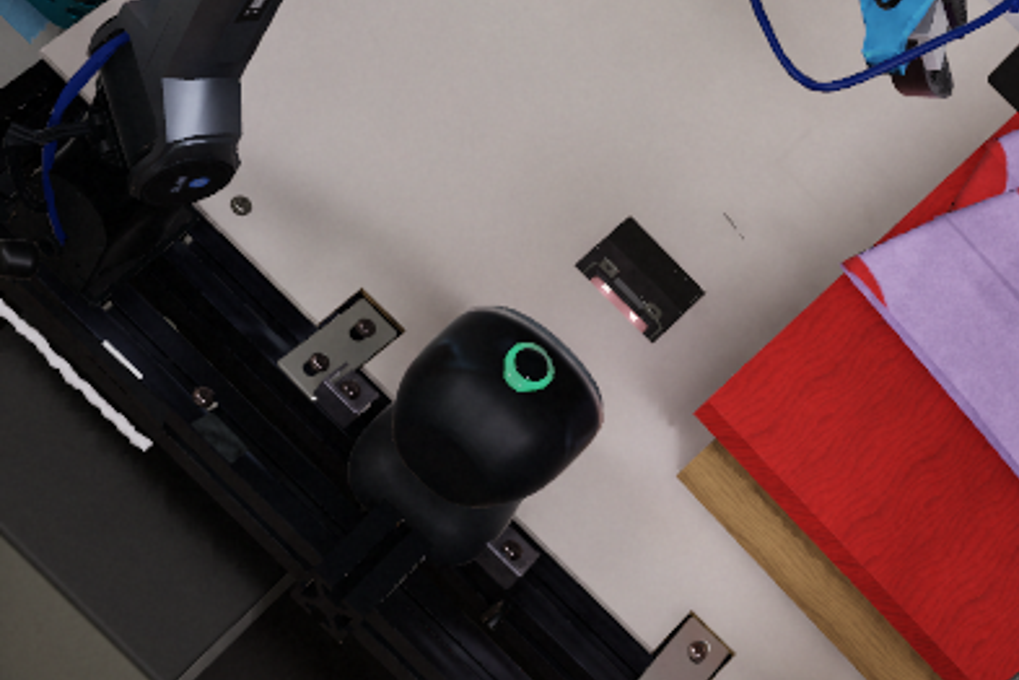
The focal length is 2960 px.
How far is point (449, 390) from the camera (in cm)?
163.7
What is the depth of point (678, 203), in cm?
193.4
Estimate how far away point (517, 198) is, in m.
1.87
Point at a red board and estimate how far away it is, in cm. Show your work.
Pixel: (836, 385)
Endpoints: (791, 599), (980, 433)
Apparent size = √((980 - 791)² + (599 - 433)²) = 252 px
Actual size ≈ 15.5 cm
Depth = focal length × actual size / apparent size = 2960 × 15.5 / 252 = 182.1 cm
